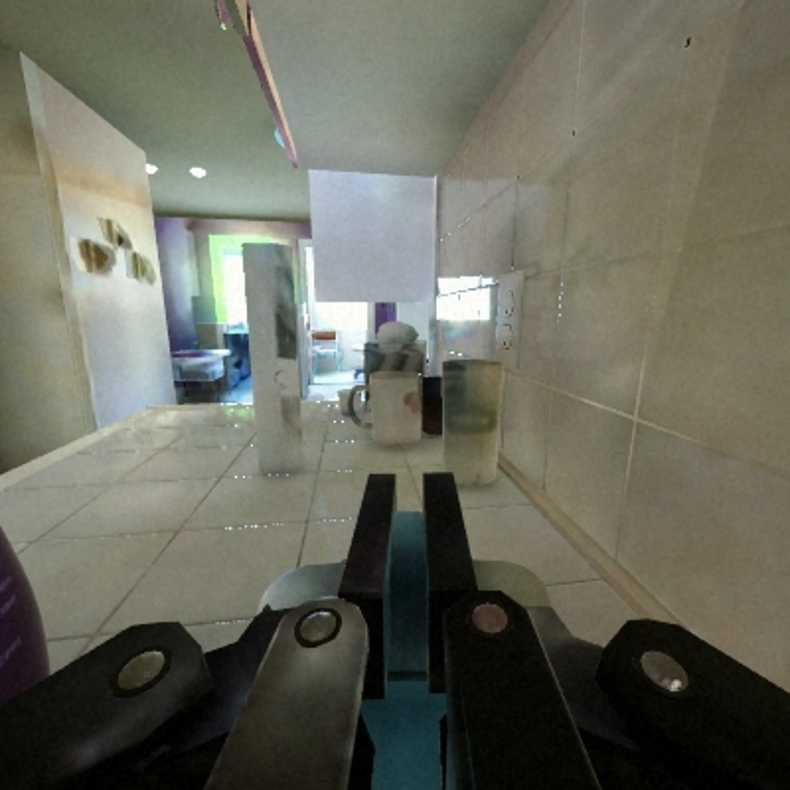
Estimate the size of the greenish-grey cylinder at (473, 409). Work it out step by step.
Real size ~ 15.0 cm
Edges: (473, 359), (473, 485)
Size in pixels = 485 - 359 = 126 px
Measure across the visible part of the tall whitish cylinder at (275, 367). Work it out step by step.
Real size ~ 26.3 cm
Edges: (265, 242), (284, 473)
Size in pixels = sqrt((284 - 265)**2 + (473 - 242)**2) = 232 px
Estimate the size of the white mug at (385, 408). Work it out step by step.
Real size ~ 10.9 cm
Edges: (348, 408), (420, 408)
Size in pixels = 420 - 348 = 72 px
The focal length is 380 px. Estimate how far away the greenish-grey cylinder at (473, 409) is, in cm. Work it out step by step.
Depth = focal length * real size / size in pixels = 380 * 15.0 / 126 = 45.2 cm
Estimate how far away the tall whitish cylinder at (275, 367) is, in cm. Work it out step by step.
Depth = focal length * real size / size in pixels = 380 * 26.3 / 232 = 43.1 cm
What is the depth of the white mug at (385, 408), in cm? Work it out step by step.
Depth = focal length * real size / size in pixels = 380 * 10.9 / 72 = 57.5 cm
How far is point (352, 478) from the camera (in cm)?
45.0
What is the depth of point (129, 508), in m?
0.38
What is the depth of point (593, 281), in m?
0.30
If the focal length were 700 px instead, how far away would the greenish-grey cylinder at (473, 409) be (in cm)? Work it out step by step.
Depth = focal length * real size / size in pixels = 700 * 15.0 / 126 = 83.3 cm
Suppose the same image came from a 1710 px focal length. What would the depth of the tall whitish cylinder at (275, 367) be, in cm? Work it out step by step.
Depth = focal length * real size / size in pixels = 1710 * 26.3 / 232 = 193.8 cm
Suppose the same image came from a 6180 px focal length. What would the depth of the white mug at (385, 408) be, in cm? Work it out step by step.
Depth = focal length * real size / size in pixels = 6180 * 10.9 / 72 = 935.6 cm
